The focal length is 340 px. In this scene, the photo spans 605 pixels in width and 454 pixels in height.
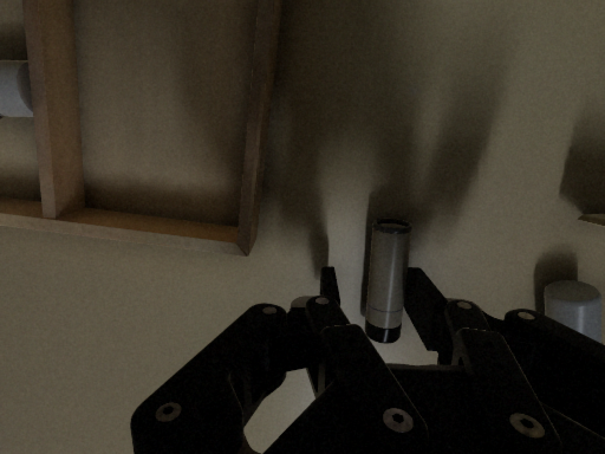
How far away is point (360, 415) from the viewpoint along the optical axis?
0.230 feet

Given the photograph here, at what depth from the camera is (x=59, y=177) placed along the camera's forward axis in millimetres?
147

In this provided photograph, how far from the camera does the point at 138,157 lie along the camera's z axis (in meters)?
0.160

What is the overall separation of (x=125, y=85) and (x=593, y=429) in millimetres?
207

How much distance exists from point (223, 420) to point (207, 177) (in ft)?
0.375

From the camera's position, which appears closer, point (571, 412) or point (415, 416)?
point (415, 416)

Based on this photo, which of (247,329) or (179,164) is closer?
(247,329)

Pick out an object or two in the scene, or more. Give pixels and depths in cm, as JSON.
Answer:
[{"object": "small cylinder", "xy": [383, 261], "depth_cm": 15.7}]

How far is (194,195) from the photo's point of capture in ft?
0.540

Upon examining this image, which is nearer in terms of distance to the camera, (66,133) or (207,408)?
(207,408)

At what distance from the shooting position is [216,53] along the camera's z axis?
0.147 meters

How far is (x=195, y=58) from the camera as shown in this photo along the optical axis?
148mm

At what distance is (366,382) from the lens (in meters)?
0.077

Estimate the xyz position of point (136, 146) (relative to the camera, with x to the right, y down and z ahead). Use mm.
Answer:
(-77, -38, 159)

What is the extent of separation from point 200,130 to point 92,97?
0.163 feet

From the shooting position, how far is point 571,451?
0.069 m

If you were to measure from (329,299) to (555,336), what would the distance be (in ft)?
0.232

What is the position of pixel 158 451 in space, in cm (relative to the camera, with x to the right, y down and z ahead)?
(-2.9, 4.5, 6.9)
